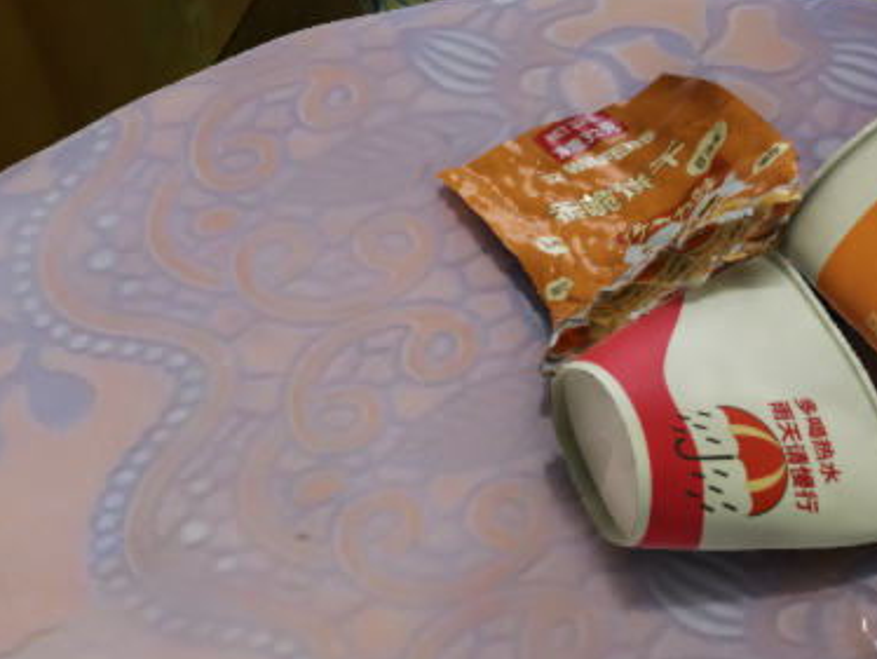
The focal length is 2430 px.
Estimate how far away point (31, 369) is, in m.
0.711
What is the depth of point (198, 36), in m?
1.127
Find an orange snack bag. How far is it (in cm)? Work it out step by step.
Position in the image: (613, 177)
Edge pixels: (519, 260), (771, 126)
Span in the image = √((771 − 519)² + (260 − 126)²) = 285 px
Real span ≈ 8.3 cm
Distance = focal length × real span / span in the image = 2430 × 8.3 / 285 = 70.8 cm
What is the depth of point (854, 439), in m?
0.650
